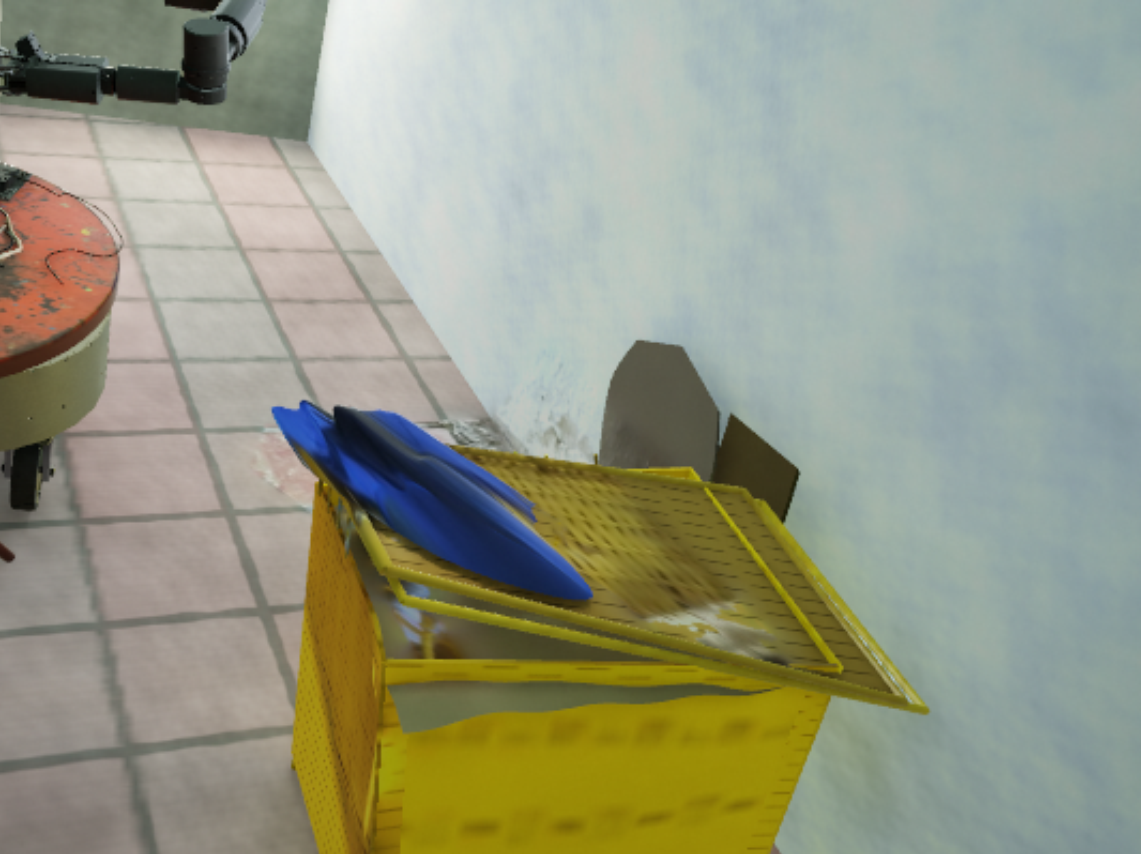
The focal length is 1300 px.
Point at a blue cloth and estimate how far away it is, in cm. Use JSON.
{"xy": [461, 512], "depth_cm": 161.8}
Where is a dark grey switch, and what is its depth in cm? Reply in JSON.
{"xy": [5, 183], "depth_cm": 192.7}
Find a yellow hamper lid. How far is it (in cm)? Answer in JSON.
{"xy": [668, 549], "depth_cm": 179.9}
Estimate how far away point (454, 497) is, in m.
1.629
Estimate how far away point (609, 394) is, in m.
2.505
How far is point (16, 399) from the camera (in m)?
2.252
